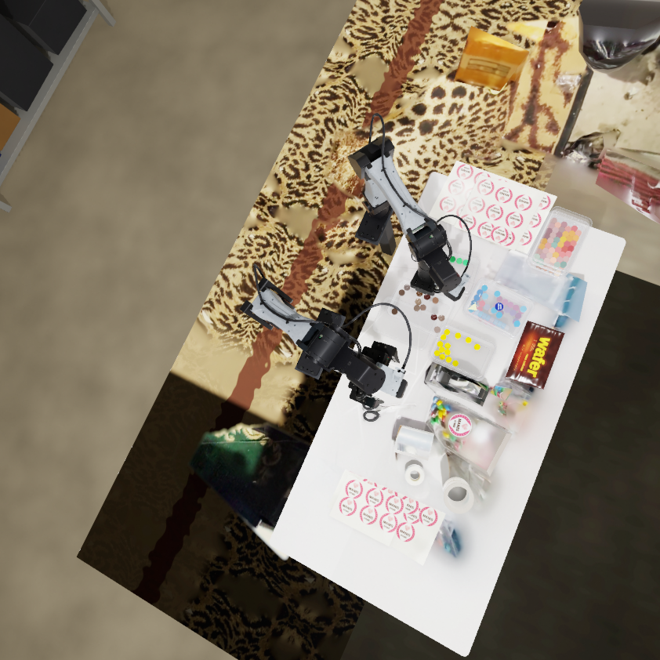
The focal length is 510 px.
In this image, the depth of the clear plastic container at pixel [564, 229] is roughly 1.42 m.
In the real scene, the blue plastic packaging at pixel [575, 303] and the brown snack bag at pixel [536, 342] are separated by 0.15 m, point to point.
The distance from the camera to the blue plastic packaging at pixel [575, 303] is 1.41 m.
Comparing point [477, 71] and the brown snack bag at pixel [536, 342], the smaller distance from the camera belongs to the brown snack bag at pixel [536, 342].
The actual distance between point [270, 320] and the black tape dispenser at pixel [459, 381] is close to 0.57 m.
The camera sees point [393, 195] at a depth of 1.15 m.
From where the picture was taken, the sticker sheet at pixel [360, 512] is about 1.45 m away.
Point [400, 515] and point [270, 320] differ in depth, and the closer of them is point [270, 320].
